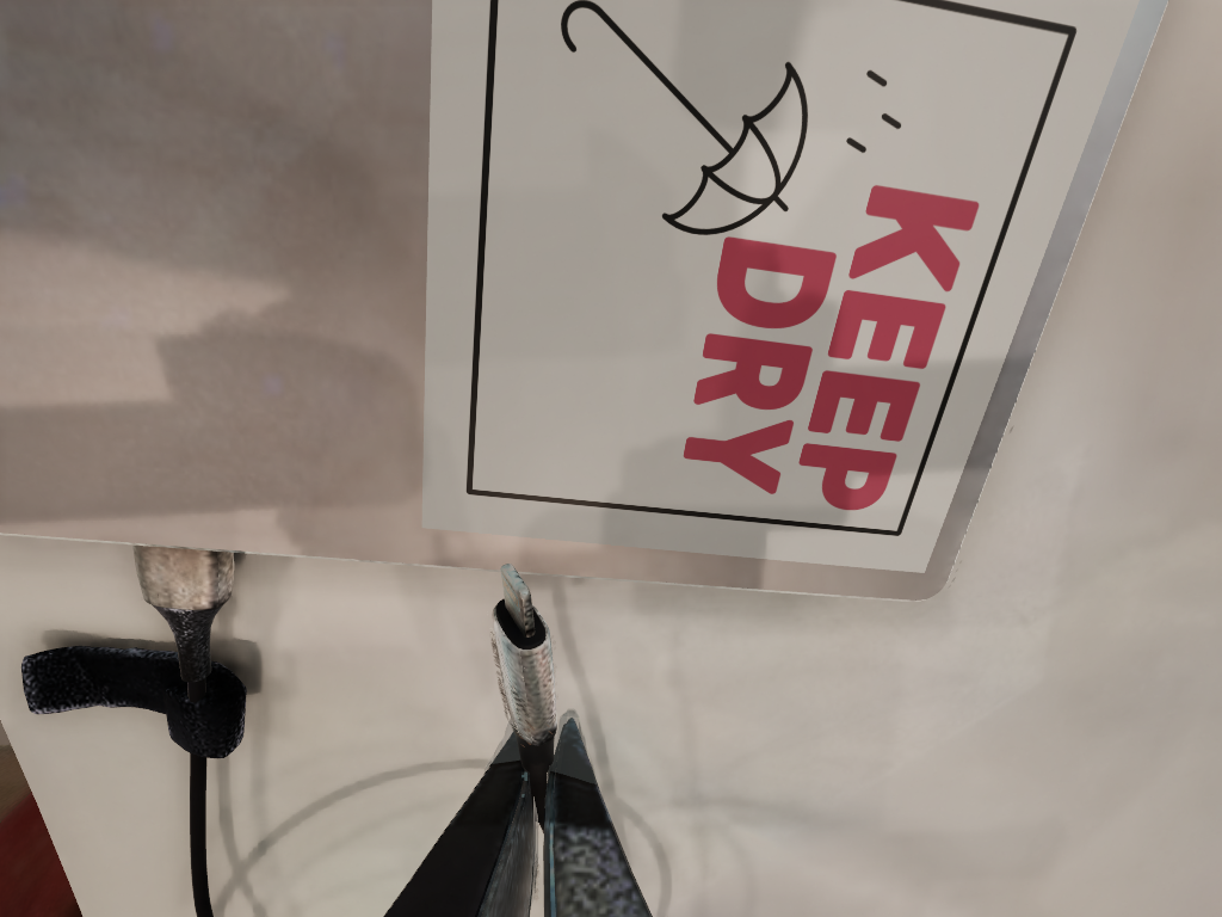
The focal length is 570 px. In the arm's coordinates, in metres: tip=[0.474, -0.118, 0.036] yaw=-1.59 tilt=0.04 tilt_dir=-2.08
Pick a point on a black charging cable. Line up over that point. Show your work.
Black charging cable: at (201, 842)
Going straight down, the gripper lands at: (553, 627)
Offset right in the image ≈ -0.081 m
Offset up in the image ≈ -0.044 m
Image right, in the arm's axes = (cos(yaw), sin(yaw)) = (cos(-1.59), sin(-1.59)) = (-0.019, -1.000)
Image up, in the arm's axes = (-sin(yaw), cos(yaw)) = (1.000, -0.019)
Move = offset right × image right + offset up × image up = -0.081 × (-0.019, -1.000) + (-0.044) × (1.000, -0.019) = (-0.042, 0.082) m
New position = tip + move = (0.474, -0.118) + (-0.042, 0.082) = (0.432, -0.036) m
Distance to move = √((-0.042)² + 0.082²) = 0.092 m
Already lined up (within 0.02 m)? 0.092 ≥ 0.02, so no
